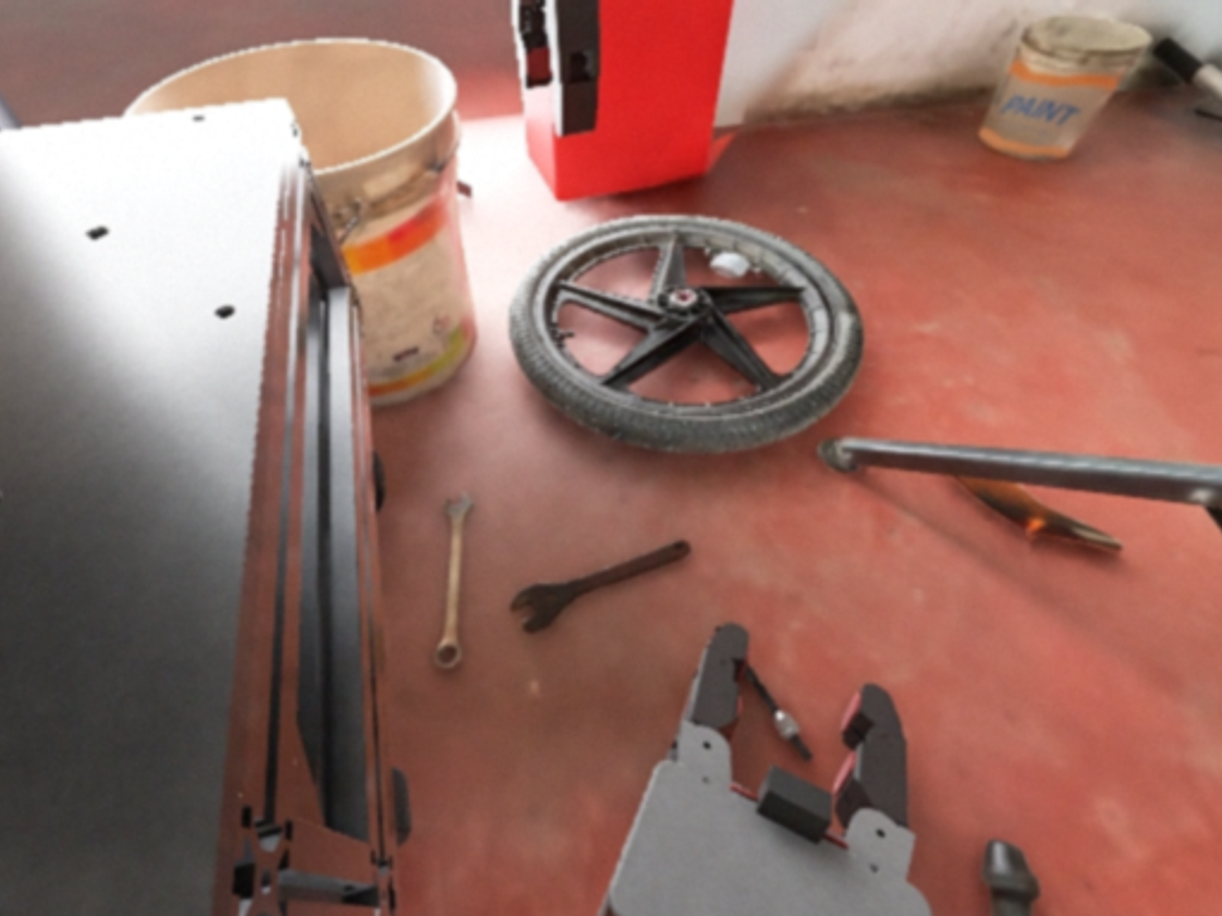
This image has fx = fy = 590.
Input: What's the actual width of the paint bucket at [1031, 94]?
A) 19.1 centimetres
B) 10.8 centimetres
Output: A
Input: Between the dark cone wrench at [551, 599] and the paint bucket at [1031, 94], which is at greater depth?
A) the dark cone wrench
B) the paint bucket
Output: B
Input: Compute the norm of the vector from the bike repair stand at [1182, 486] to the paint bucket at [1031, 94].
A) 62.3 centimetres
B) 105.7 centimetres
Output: B
